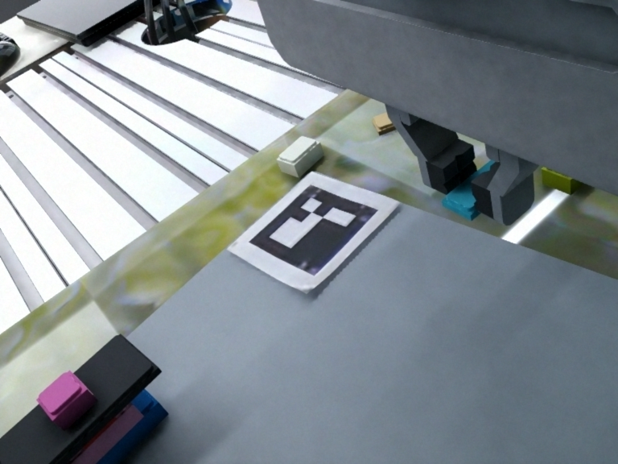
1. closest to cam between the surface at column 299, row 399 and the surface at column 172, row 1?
The surface at column 299, row 399
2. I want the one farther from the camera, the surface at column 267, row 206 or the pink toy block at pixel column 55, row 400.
The surface at column 267, row 206
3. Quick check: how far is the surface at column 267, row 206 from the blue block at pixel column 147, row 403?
Around 135 mm
